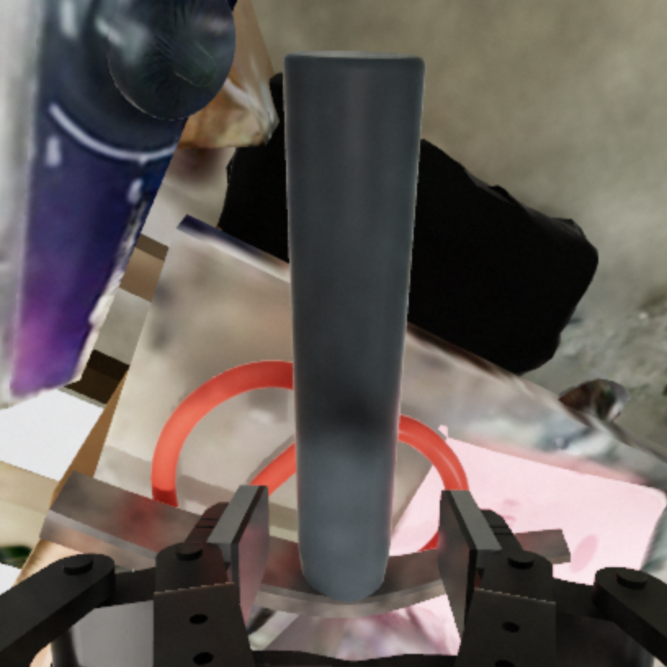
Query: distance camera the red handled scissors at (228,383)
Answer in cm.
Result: Around 18.7 cm.
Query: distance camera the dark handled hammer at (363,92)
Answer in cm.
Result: Around 12.4 cm.
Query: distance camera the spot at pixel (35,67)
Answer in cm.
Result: Around 15.4 cm.
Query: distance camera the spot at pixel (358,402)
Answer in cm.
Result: Around 15.6 cm.
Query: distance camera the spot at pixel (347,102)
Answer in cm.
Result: Around 12.5 cm.
